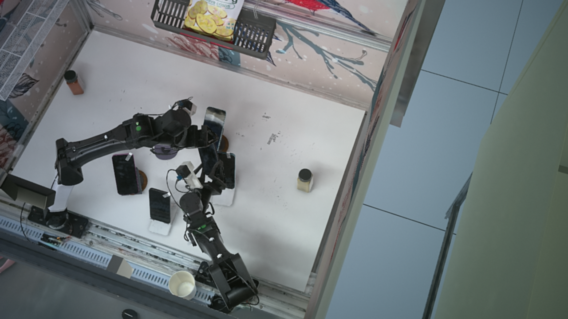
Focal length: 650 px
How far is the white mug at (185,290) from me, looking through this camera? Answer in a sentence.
The depth of the white mug at (185,290) is 207 centimetres.
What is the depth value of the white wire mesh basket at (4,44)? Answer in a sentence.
Along the camera's viewing axis, the white wire mesh basket at (4,44) is 205 centimetres out.
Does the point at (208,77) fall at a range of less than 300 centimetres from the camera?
Yes
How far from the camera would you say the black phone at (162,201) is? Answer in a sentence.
By my estimate, the black phone at (162,201) is 207 centimetres from the camera.
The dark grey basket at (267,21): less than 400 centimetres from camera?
Yes
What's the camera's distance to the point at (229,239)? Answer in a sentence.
In camera coordinates, the point at (229,239) has a depth of 216 centimetres.
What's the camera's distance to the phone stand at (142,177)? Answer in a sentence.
Measured from the camera, the phone stand at (142,177) is 224 centimetres away.
